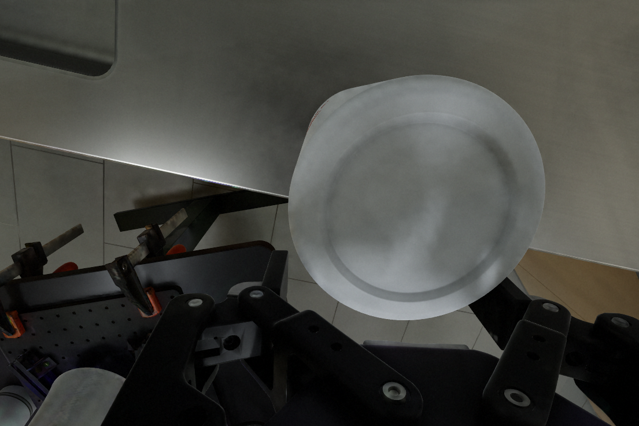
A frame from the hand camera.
Query: What's the horizontal offset of the spot at x=103, y=157 from the tool tip in this view (inches)? Leave out the unit. Use signs: + is right.
Result: -9
Query: How far must the arm move sideways so the gripper is aligned with the spot at x=597, y=33 (inches)? Leave out the unit. Positive means right.
Result: 8
Query: In the approach direction, what's the distance between the fingertips and the spot at x=597, y=33 (inches)? Leave out the unit.
Result: 7
Query: What horizontal-and-vertical displacement aligns the gripper with the spot at x=392, y=7 (inches)? Leave out the unit. Count right and down as positive.
Result: [1, -6]
